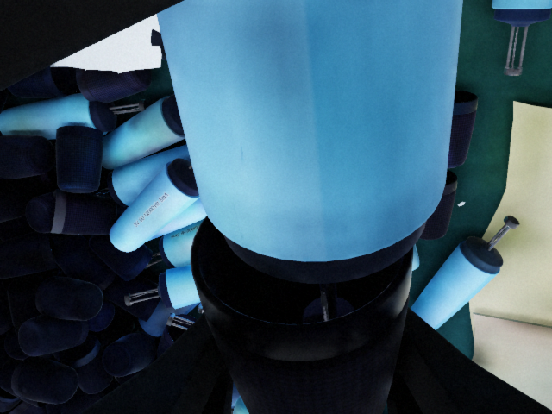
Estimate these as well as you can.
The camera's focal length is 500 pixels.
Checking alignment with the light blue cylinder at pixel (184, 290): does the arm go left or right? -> Left.
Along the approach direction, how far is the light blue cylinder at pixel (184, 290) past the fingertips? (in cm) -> Approx. 25.6 cm.
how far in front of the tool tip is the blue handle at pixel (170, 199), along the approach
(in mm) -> Approx. 245 mm.
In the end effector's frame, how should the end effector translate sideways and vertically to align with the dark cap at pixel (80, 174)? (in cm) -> Left 16.7 cm, down 8.8 cm.
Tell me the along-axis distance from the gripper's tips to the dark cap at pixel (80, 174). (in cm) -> Approx. 26.1 cm.
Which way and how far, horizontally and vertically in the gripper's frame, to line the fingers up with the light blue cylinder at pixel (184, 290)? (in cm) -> Left 9.5 cm, down 19.5 cm.
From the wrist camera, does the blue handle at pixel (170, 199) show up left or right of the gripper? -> Left.
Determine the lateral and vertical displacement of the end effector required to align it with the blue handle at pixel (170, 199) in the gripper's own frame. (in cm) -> Left 9.5 cm, down 10.1 cm.
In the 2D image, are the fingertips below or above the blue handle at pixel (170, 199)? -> Below.
